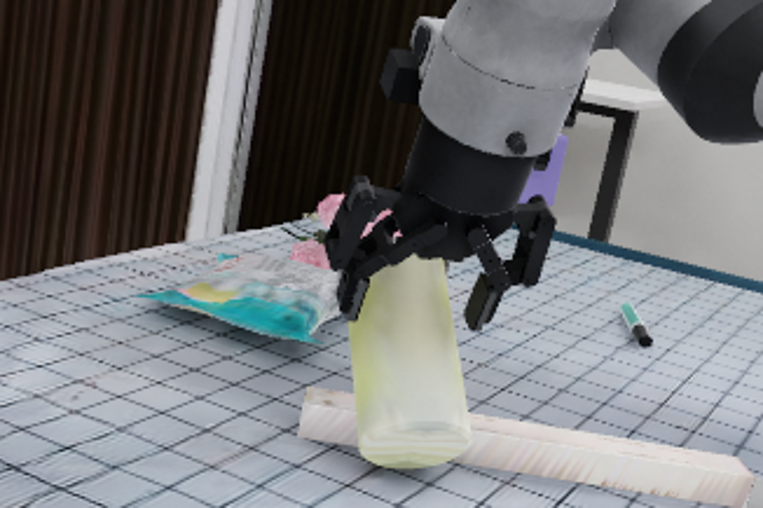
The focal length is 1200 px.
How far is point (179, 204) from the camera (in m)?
1.50
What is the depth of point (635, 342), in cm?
124.4
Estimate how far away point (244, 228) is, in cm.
207.1
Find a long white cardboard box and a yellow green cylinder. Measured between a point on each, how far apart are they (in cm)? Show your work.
Long white cardboard box: at (574, 445), depth ≈ 85.0 cm
Yellow green cylinder: at (429, 427), depth ≈ 77.0 cm
Difference across the image ≈ 11.3 cm
Depth difference = 85.0 - 77.0 = 8.0 cm
Straight-line distance = √(difference across the image² + depth difference²) = √(11.3² + 8.0²) = 13.8 cm
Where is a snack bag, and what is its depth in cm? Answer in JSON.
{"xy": [218, 293], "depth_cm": 107.3}
